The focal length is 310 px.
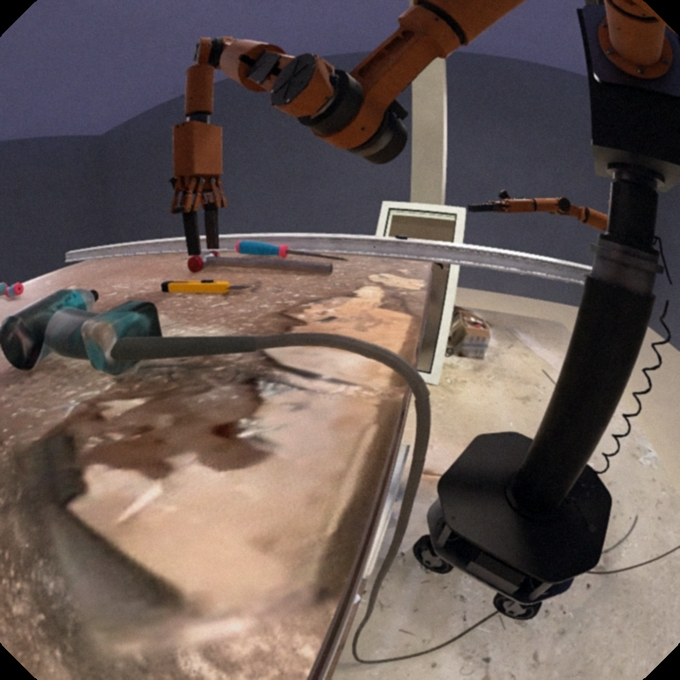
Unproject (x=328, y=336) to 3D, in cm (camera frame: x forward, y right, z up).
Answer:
(22.7, -0.8, 0.2)

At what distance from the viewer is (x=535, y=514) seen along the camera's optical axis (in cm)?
59.8

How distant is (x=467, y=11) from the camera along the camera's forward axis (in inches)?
5.52

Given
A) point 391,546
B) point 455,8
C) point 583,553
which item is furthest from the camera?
point 583,553

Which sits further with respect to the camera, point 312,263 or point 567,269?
point 567,269

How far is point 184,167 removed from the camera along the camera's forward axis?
1.160ft

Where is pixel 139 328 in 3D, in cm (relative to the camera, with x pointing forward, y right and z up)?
(22.5, -16.8, 1.0)

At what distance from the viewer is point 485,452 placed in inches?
32.99

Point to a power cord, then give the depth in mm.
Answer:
(413,477), 223 mm

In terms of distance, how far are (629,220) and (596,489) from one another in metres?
0.75

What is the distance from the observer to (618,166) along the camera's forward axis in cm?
32.6

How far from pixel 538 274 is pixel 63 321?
2.663 ft

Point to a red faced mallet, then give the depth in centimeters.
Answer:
(213, 256), 57.8 centimeters

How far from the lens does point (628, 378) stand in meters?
0.42

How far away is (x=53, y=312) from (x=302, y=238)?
1.908 ft

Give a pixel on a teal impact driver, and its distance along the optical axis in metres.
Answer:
(116, 341), 0.202 metres

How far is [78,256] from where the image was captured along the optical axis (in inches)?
38.63

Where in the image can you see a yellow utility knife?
(210, 283)

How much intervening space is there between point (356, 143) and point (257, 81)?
0.393 ft

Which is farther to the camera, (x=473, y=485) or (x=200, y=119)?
(x=473, y=485)

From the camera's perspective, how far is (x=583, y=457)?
0.50 metres
